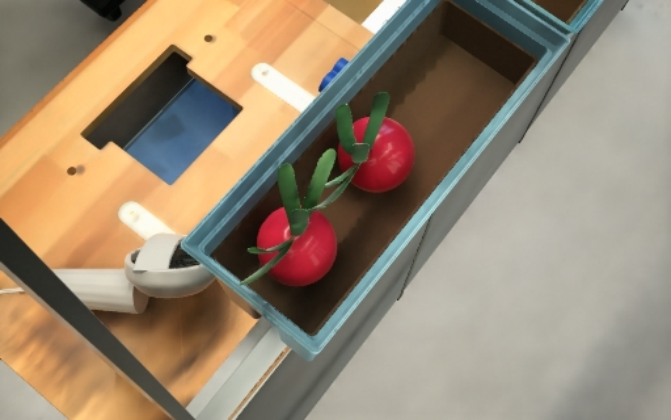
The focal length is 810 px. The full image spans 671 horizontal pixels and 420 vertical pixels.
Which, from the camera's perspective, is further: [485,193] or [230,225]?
[485,193]

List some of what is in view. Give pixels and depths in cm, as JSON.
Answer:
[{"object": "toy radishes", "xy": [382, 158], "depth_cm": 49.1}, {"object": "toy radish", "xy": [307, 250], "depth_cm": 46.4}]

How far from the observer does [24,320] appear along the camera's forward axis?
60.2 cm

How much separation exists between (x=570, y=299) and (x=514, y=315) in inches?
3.62

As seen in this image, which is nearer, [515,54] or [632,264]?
[515,54]

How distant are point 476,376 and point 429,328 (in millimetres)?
96

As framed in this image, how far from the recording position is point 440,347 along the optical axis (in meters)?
1.192

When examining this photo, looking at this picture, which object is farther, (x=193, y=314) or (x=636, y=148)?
(x=636, y=148)

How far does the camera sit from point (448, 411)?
1.157 metres

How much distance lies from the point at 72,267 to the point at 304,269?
23.8 cm

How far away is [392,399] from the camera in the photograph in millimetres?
1161

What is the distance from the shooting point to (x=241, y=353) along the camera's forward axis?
0.501 m

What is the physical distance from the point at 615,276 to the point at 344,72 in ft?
2.884

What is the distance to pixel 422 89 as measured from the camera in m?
0.562

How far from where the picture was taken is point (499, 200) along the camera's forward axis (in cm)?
128.5

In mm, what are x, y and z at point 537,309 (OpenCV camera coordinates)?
(306, 149, 1219)

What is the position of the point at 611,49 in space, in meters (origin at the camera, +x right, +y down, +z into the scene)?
(0.479, -0.278, 1.400)

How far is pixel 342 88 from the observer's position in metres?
0.506
